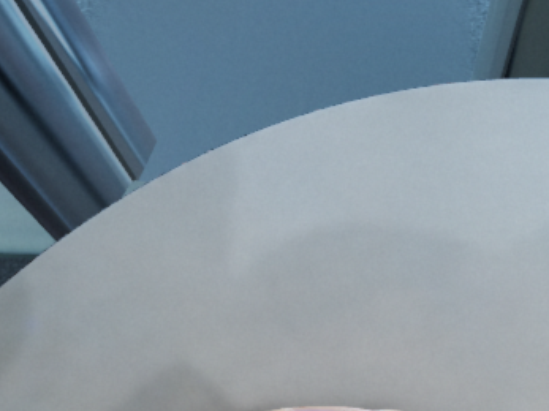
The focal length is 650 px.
Is it the surface at (377, 169) or the surface at (423, 353) that's closer to the camera?
surface at (423, 353)
Estimate how far from the lens the surface at (71, 239) is. Use centimeters.
42.4
Quick check: how far is the surface at (141, 293) from the surface at (423, 353) (centimeters)?
17.0
